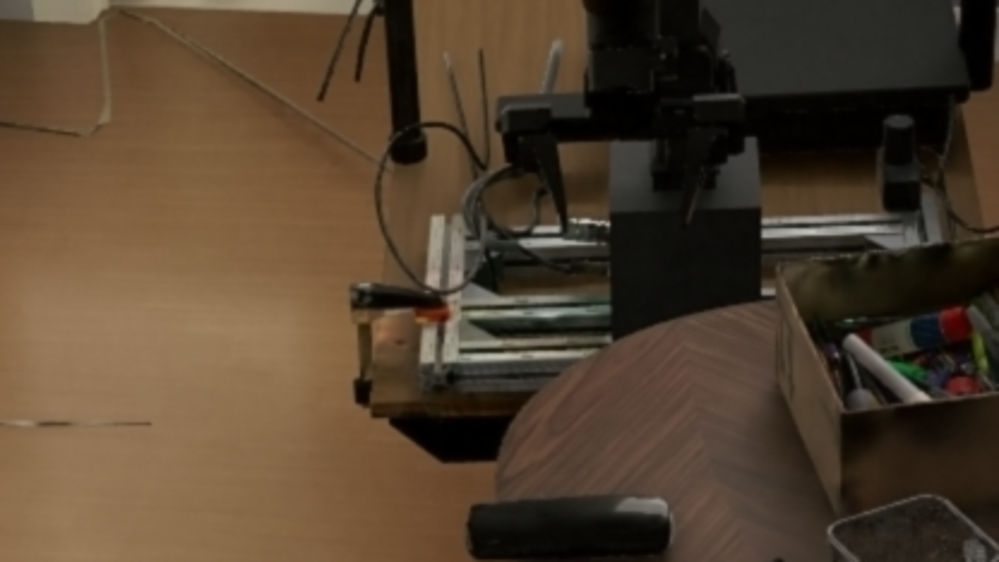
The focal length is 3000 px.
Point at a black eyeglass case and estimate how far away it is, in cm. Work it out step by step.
Pixel: (635, 522)
Endpoints: (465, 528), (674, 528)
Size in pixels = 674 - 465 = 209 px
Real size ≈ 16.2 cm
Depth = focal length * real size / size in pixels = 3000 * 16.2 / 209 = 232.5 cm
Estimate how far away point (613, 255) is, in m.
2.832
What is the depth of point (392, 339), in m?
3.033
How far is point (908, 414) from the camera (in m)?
2.294
